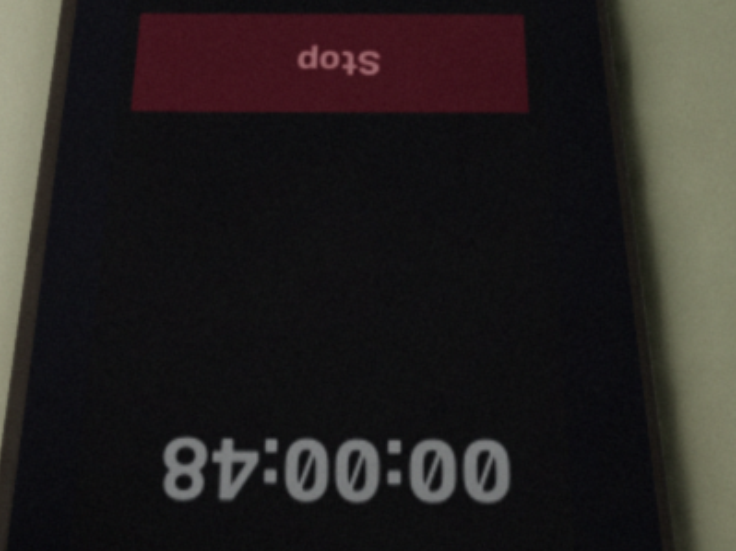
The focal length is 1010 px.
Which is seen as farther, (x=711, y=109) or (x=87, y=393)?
(x=711, y=109)

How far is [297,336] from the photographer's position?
0.132 m

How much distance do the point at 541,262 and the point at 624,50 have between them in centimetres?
4.7

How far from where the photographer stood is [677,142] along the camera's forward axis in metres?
0.159

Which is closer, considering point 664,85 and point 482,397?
point 482,397

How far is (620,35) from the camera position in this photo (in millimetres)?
166

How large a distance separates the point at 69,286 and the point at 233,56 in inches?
1.67

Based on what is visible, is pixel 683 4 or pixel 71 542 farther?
pixel 683 4

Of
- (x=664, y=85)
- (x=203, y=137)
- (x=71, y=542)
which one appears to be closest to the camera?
(x=71, y=542)

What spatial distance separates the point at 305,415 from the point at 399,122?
0.045 meters

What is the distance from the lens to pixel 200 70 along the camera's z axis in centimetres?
14.6

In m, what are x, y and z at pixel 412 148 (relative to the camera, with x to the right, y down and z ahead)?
(0.006, -0.018, 0.144)

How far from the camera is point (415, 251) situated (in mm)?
138

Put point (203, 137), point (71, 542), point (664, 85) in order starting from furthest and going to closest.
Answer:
point (664, 85)
point (203, 137)
point (71, 542)

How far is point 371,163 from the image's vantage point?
0.468 ft

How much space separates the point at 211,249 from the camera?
136 millimetres

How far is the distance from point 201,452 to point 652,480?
5.6 centimetres

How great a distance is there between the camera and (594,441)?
0.427 ft

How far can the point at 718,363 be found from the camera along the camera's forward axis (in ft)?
0.480

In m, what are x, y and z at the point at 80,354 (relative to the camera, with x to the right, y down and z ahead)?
(-0.038, 0.010, 0.129)

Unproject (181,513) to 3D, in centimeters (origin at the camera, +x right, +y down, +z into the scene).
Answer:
(-2.3, 2.9, 12.3)

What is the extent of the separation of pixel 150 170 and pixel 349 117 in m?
0.030

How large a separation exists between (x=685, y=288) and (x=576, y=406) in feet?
0.101
